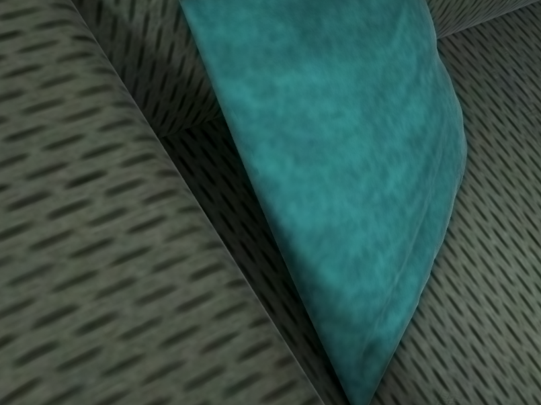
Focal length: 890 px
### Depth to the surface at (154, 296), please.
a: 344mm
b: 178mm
a

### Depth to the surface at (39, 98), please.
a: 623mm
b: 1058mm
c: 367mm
c

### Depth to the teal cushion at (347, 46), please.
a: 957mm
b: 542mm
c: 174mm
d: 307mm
b

